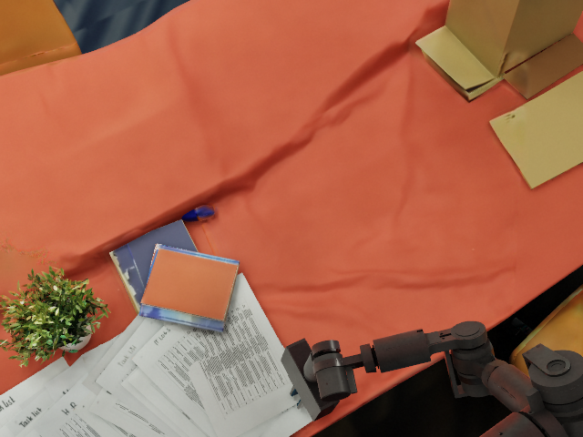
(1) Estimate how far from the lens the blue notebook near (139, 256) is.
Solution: Depth: 5.5 feet.
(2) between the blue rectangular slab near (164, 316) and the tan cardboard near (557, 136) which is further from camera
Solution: Farther: the tan cardboard
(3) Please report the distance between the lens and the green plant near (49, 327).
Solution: About 4.7 feet.
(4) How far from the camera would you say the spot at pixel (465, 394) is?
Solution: Looks like 4.1 feet.
